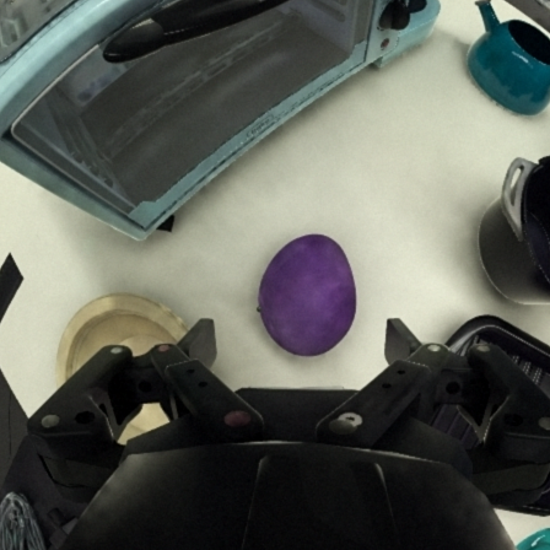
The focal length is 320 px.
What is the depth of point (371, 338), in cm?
24.9
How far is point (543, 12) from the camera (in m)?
0.431
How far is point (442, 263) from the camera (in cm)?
26.2
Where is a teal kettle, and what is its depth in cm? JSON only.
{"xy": [516, 54], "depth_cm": 24.6}
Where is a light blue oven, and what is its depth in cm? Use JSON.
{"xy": [287, 10], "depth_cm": 15.7}
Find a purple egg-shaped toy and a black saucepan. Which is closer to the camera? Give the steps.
Purple egg-shaped toy: pixel (295, 305), depth ≈ 19.4 cm
Black saucepan: pixel (543, 227), depth ≈ 26.5 cm
Depths: 19.4 < 26.5
Closer: purple egg-shaped toy
